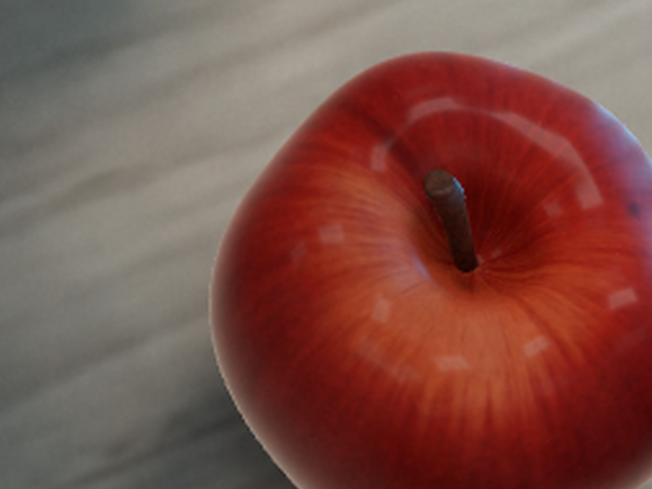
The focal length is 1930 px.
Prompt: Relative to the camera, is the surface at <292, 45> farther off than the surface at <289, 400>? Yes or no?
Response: Yes

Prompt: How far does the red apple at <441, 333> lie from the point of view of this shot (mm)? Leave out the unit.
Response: 259

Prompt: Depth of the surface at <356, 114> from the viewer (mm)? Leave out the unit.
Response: 275

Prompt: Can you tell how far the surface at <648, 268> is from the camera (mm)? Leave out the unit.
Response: 264

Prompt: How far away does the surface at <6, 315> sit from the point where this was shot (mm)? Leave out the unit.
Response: 335

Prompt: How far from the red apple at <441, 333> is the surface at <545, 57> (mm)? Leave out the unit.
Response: 117

